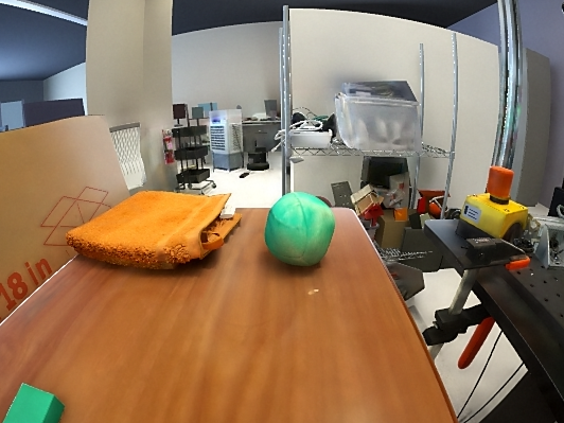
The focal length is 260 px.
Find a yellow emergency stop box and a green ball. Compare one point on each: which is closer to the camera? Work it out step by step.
Yellow emergency stop box: at (480, 210), depth ≈ 26.0 cm
Green ball: at (301, 231), depth ≈ 21.0 cm
Compare the depths: 21.0 < 26.0
Closer: green ball
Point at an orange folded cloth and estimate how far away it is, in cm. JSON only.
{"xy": [158, 245], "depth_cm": 21.7}
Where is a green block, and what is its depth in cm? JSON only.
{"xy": [53, 399], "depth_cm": 7.7}
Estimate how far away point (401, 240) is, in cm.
133.5
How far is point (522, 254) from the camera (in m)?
0.19
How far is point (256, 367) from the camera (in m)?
0.14
